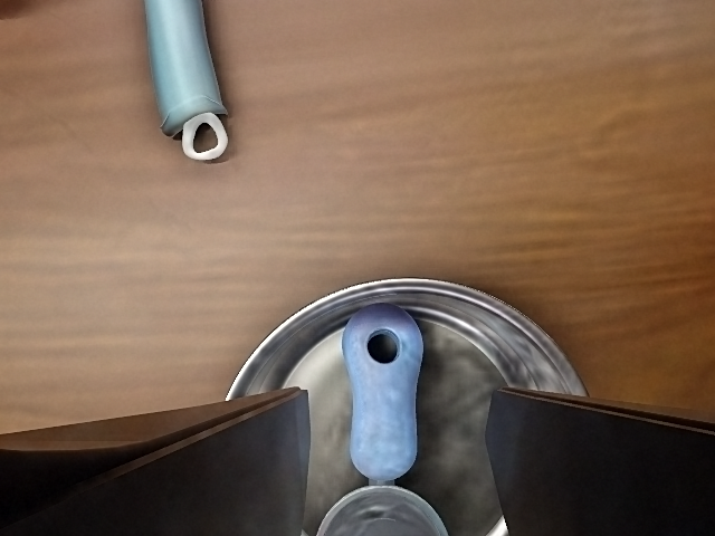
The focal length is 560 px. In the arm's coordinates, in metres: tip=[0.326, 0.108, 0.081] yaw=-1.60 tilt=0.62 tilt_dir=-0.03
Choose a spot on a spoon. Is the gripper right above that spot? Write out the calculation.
Spoon: at (373, 515)
Going straight down, the gripper lands at: (384, 368)
Error right in the image ≈ -0.003 m
Error up in the image ≈ -0.044 m
Image right, in the arm's axes = (cos(yaw), sin(yaw)) = (cos(-1.60), sin(-1.60)) = (-0.029, -1.000)
Image up, in the arm's axes = (-sin(yaw), cos(yaw)) = (1.000, -0.029)
Move = error right * image right + error up * image up = -0.003 * (-0.029, -1.000) + (-0.044) * (1.000, -0.029) = (-0.044, 0.004) m
Target = tip + move = (0.326, 0.108) + (-0.044, 0.004) = (0.282, 0.112) m
Distance to move = sqrt((-0.044)^2 + 0.004^2) = 0.044 m
Lined up (within 0.02 m)? 0.044 >= 0.02, so no
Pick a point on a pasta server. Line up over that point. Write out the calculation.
Pasta server: at (180, 55)
Going straight down, the gripper lands at: (384, 368)
Error right in the image ≈ -0.058 m
Error up in the image ≈ 0.087 m
Image right, in the arm's axes = (cos(yaw), sin(yaw)) = (cos(-1.60), sin(-1.60)) = (-0.029, -1.000)
Image up, in the arm's axes = (-sin(yaw), cos(yaw)) = (1.000, -0.029)
Move = error right * image right + error up * image up = -0.058 * (-0.029, -1.000) + 0.087 * (1.000, -0.029) = (0.089, 0.055) m
Target = tip + move = (0.326, 0.108) + (0.089, 0.055) = (0.415, 0.163) m
Distance to move = sqrt(0.089^2 + 0.055^2) = 0.105 m
Lined up to begin with (within 0.02 m)? 0.105 >= 0.02, so no
